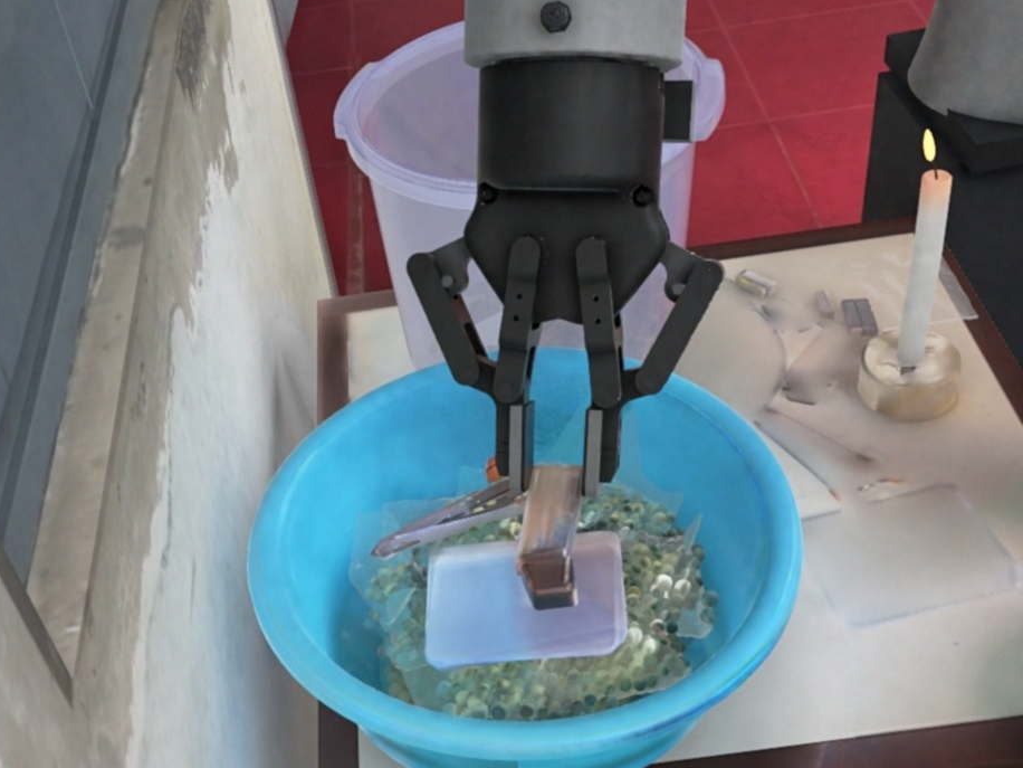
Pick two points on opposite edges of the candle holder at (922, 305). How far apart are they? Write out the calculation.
Actual size ≈ 14.1 cm
Edge pixels: (900, 418), (949, 173)
Apparent size = √((949 - 900)² + (418 - 173)²) = 250 px
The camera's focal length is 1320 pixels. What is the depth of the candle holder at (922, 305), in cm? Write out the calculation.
Depth = focal length · actual size / apparent size = 1320 · 14.1 / 250 = 74.4 cm
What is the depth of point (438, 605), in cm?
60.0
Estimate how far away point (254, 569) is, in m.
0.594
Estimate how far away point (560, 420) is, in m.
0.694
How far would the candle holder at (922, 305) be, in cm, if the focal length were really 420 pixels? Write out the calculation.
Depth = focal length · actual size / apparent size = 420 · 14.1 / 250 = 23.7 cm
